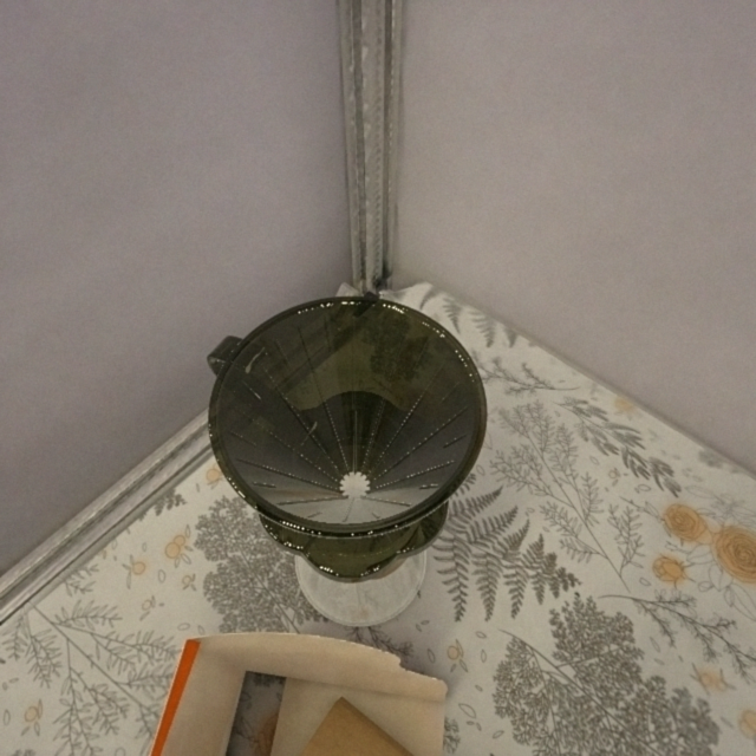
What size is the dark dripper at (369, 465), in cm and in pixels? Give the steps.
Actual size: about 12.3 cm
Edges: (297, 304), (410, 556)
Size in pixels = sqrt((410 - 297)^2 + (556 - 304)^2) = 276 px
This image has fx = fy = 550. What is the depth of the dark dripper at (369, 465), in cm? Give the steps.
Distance = focal length * actual size / size in pixels = 550 * 12.3 / 276 = 24.5 cm
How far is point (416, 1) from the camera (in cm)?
35.4
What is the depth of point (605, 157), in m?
0.337
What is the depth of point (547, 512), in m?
0.406
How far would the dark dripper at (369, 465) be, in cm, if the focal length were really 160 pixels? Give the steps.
Distance = focal length * actual size / size in pixels = 160 * 12.3 / 276 = 7.1 cm
